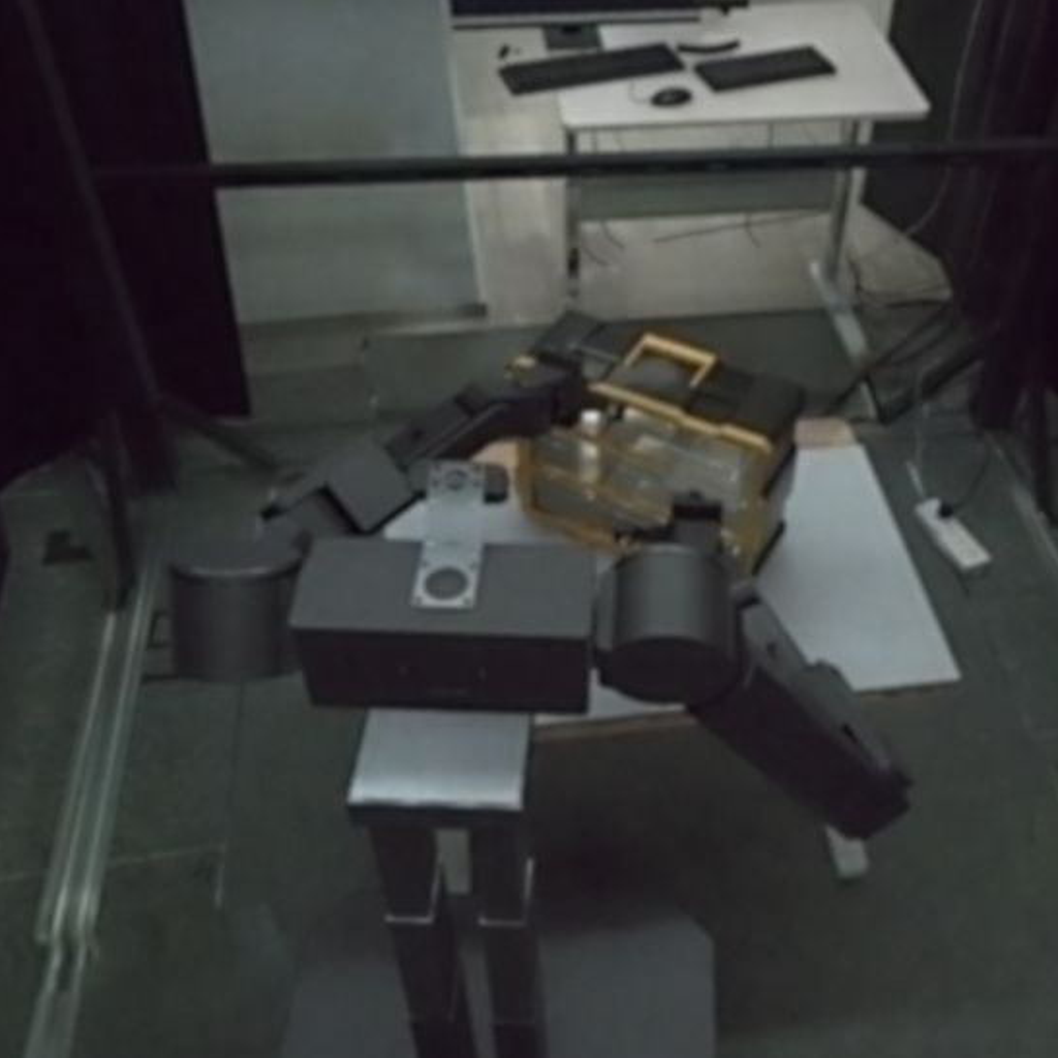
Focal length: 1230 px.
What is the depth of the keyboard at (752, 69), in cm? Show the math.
Actual span ≈ 31.9 cm
Opposite edges: (699, 78), (829, 58)
Span in pixels = √((829 - 699)² + (78 - 58)²) = 132 px
Depth = focal length · actual span / span in pixels = 1230 · 31.9 / 132 = 297.2 cm
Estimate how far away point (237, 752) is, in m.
2.34
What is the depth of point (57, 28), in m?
2.24
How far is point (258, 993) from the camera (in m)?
2.01
